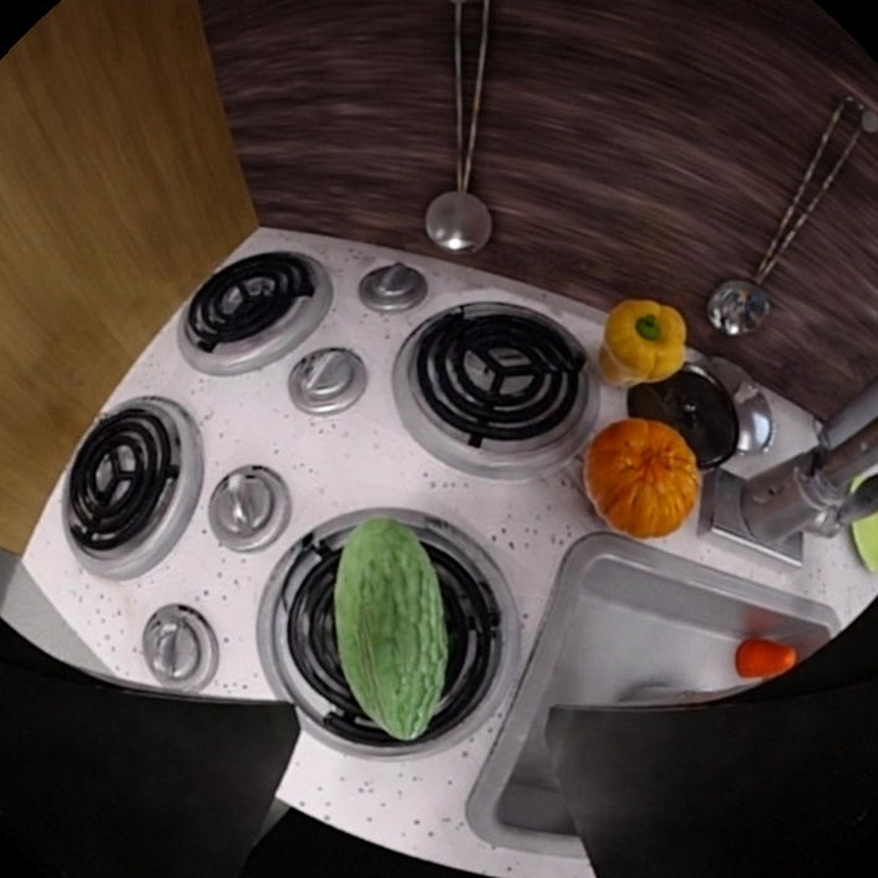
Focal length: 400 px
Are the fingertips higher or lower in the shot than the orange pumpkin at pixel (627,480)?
In the shot, the fingertips appear lower than the orange pumpkin at pixel (627,480).
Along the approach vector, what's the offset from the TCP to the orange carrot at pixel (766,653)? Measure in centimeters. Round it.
Something like 10 cm.
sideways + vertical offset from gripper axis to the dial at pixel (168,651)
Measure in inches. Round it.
Shift 5 in to the left and 2 in down.
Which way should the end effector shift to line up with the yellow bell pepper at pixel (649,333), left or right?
I'd say right.
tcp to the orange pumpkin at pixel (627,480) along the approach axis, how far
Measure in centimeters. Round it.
10 cm.
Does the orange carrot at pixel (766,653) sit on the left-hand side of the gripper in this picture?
No
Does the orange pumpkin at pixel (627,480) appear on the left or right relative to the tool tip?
Hmm, right.
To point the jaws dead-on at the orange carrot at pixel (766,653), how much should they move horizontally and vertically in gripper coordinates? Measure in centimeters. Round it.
To center the orange carrot at pixel (766,653) on the tool axis, the gripper moves 24 cm to the right and 9 cm down.
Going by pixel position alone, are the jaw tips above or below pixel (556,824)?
In the picture, the jaw tips are above pixel (556,824).
